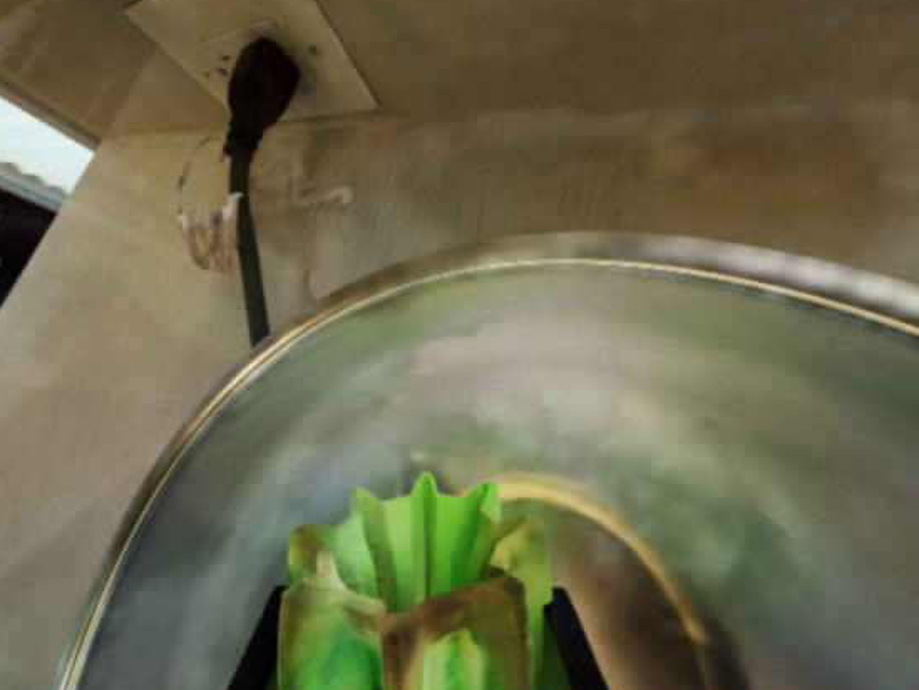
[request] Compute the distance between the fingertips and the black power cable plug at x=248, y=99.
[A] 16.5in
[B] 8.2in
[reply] B
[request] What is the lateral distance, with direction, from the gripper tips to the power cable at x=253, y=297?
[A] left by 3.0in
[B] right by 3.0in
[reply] A
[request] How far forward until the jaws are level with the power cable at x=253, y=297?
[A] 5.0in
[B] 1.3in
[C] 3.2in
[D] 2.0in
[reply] C
